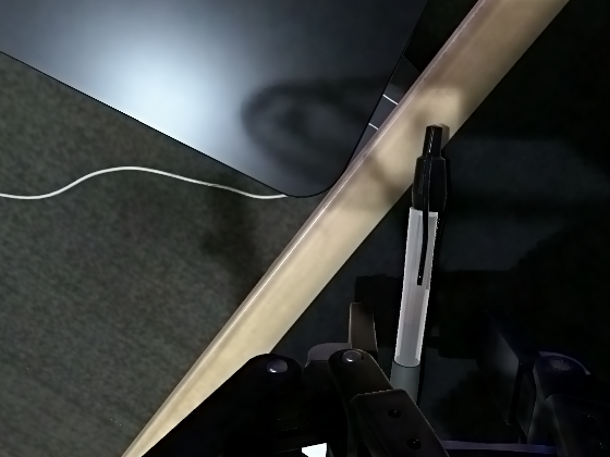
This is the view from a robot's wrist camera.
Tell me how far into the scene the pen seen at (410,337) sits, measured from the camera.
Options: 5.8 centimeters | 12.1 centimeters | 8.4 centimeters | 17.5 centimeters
17.5 centimeters
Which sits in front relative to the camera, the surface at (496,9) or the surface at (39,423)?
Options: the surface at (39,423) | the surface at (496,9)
the surface at (496,9)
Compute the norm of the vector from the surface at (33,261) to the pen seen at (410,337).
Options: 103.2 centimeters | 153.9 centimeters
103.2 centimeters
